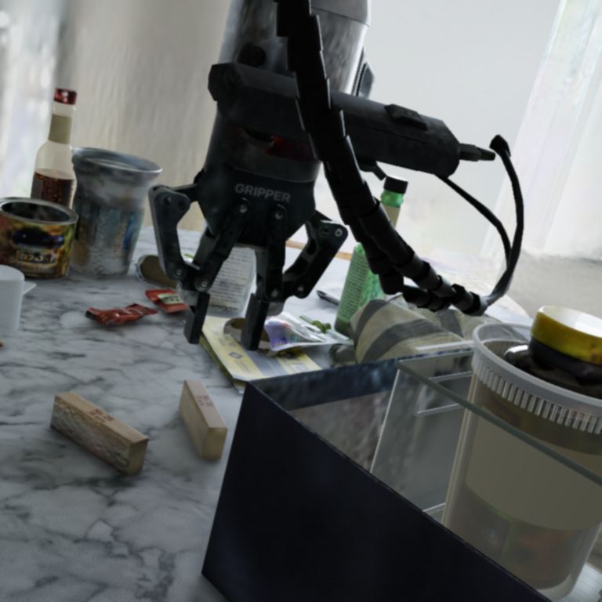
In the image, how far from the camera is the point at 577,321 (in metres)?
0.477

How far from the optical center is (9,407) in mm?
569

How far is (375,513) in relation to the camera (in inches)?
13.72

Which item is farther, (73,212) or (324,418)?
(73,212)

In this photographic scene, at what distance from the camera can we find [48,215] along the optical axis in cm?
88.0

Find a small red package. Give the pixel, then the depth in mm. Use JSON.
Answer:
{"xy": [125, 315], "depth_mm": 759}

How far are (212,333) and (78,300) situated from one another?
0.453 ft

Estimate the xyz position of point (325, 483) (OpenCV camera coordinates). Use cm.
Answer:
(1.1, 8.3, 37.1)

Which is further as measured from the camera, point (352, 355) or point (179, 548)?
point (352, 355)

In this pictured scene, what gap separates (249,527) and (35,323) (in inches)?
15.01

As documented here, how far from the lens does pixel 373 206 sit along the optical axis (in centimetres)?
28.5

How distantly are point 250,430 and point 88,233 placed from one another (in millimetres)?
508

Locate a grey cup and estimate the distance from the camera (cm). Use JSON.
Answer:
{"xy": [130, 181], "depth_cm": 84.2}

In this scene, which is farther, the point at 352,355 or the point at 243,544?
the point at 352,355

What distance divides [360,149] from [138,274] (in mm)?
502

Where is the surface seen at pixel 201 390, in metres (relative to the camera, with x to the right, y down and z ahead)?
(-0.075, 0.067, 0.608)

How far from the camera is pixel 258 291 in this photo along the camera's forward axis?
57.1 cm

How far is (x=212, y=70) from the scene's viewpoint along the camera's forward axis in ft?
1.470

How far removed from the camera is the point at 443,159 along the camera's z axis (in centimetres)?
47.0
